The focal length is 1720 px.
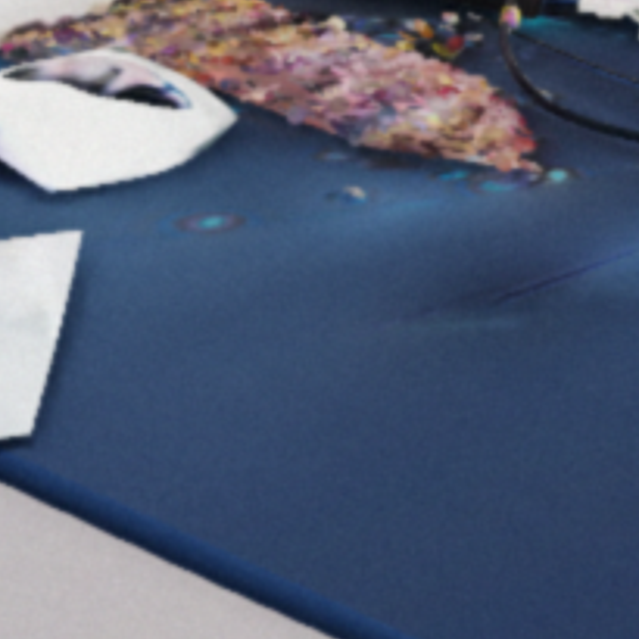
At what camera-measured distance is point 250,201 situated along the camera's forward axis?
64.3cm

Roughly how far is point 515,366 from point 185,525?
0.14 metres

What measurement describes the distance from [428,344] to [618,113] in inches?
8.77

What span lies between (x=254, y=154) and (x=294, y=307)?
11.1 cm

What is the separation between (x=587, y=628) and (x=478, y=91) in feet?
1.04

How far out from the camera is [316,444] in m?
0.52

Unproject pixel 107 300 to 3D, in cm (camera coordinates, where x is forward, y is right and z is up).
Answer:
(57.2, -7.0, 0.6)

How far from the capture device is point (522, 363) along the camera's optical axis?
1.867ft

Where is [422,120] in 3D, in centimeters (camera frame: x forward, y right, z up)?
(69.8, 4.1, 7.9)

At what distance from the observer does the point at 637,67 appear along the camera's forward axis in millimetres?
797

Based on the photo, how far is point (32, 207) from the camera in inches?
24.39

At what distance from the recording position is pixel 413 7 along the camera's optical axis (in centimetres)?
82.4

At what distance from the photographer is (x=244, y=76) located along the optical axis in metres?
0.72

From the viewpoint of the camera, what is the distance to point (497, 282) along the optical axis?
0.61 meters

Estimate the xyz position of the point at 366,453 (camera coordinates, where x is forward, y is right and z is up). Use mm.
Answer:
(515, 14, -40)

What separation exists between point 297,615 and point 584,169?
30.1 cm

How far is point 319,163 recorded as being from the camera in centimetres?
67.5

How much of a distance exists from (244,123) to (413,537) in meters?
0.26
